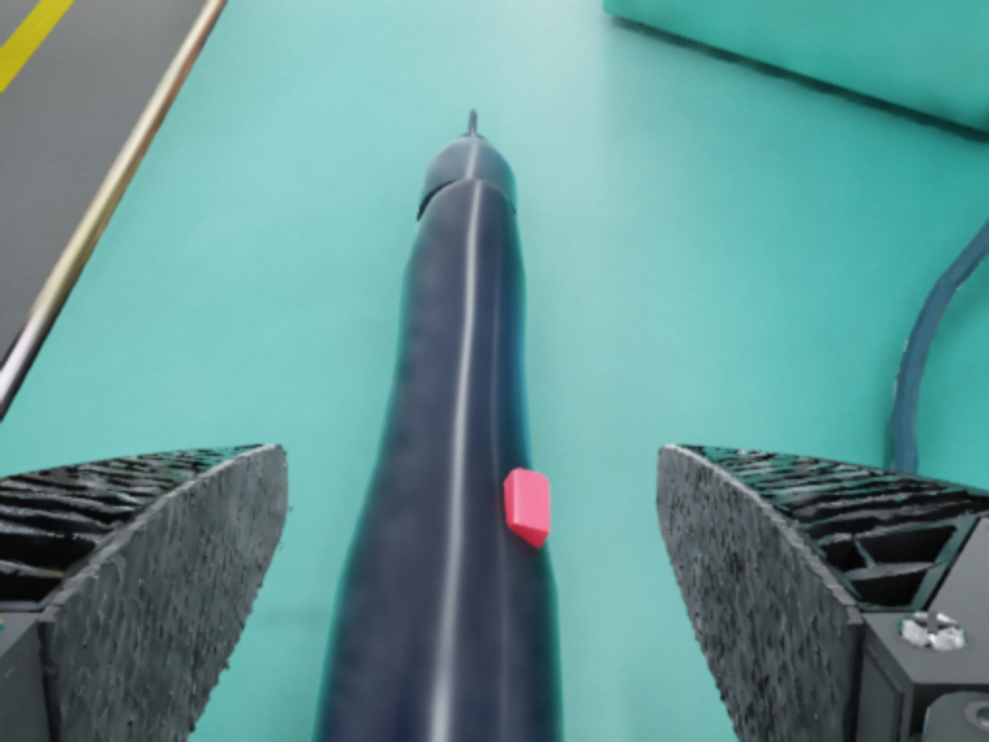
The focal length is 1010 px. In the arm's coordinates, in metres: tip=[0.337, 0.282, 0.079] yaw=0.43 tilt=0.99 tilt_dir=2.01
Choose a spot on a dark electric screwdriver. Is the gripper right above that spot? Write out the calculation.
Dark electric screwdriver: pixel (483, 570)
Spot straight below the gripper: (476, 562)
Error right in the picture: about 0.001 m
Error up in the picture: about -0.002 m
Picture right, in the arm's axes = (cos(yaw), sin(yaw)) = (cos(0.43), sin(0.43)) = (0.909, 0.417)
Picture up, in the arm's axes = (-sin(yaw), cos(yaw)) = (-0.417, 0.909)
Move = error right * picture right + error up * picture up = 0.001 * (0.909, 0.417) + (-0.002) * (-0.417, 0.909) = (0.002, -0.001) m
Goal = tip + move = (0.337, 0.282) + (0.002, -0.001) = (0.339, 0.281) m
Distance to move = sqrt(0.002^2 + (-0.001)^2) = 0.002 m
Lined up (within 0.02 m)? 0.002 < 0.02, so yes
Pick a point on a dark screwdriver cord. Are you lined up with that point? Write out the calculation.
Dark screwdriver cord: pixel (939, 302)
Spot straight below the gripper: (476, 562)
Error right in the picture: about 0.110 m
Error up in the picture: about 0.089 m
Picture right, in the arm's axes = (cos(yaw), sin(yaw)) = (cos(0.43), sin(0.43)) = (0.909, 0.417)
Picture up, in the arm's axes = (-sin(yaw), cos(yaw)) = (-0.417, 0.909)
Move = error right * picture right + error up * picture up = 0.110 * (0.909, 0.417) + 0.089 * (-0.417, 0.909) = (0.063, 0.127) m
Goal = tip + move = (0.337, 0.282) + (0.063, 0.127) = (0.400, 0.409) m
Distance to move = sqrt(0.063^2 + 0.127^2) = 0.142 m
Lined up (within 0.02 m)? 0.142 >= 0.02, so no
